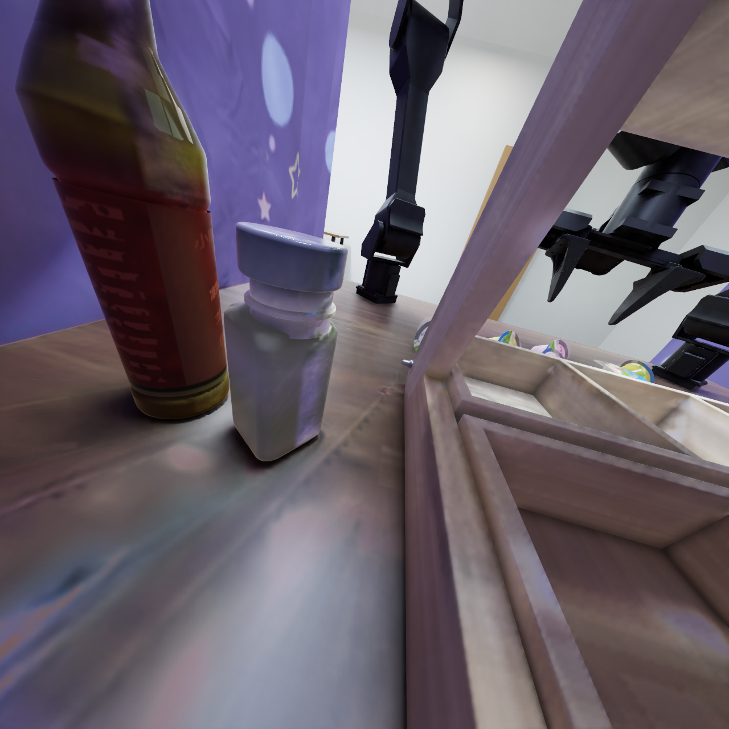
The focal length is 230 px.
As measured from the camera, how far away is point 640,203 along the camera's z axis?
0.854 ft

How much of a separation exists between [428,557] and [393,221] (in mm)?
404

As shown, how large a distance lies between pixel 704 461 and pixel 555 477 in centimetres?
9.0

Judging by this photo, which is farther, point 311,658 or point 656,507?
point 656,507

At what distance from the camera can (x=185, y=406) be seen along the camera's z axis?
0.405 ft

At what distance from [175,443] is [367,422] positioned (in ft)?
0.36

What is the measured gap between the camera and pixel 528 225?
0.08m

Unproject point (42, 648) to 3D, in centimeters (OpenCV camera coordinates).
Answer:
(-8.7, 7.7, 6.1)

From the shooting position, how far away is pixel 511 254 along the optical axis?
0.300 ft

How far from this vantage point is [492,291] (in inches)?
4.07

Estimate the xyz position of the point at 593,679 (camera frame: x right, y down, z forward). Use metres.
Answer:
(0.077, 0.106, 0.076)

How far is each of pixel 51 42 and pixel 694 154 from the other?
0.49m

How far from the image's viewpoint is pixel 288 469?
11.8 centimetres

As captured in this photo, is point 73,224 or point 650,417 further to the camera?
point 650,417

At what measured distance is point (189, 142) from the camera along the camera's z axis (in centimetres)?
8.1

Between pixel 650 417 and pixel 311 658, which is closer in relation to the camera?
pixel 311 658

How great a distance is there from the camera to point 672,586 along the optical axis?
108 millimetres
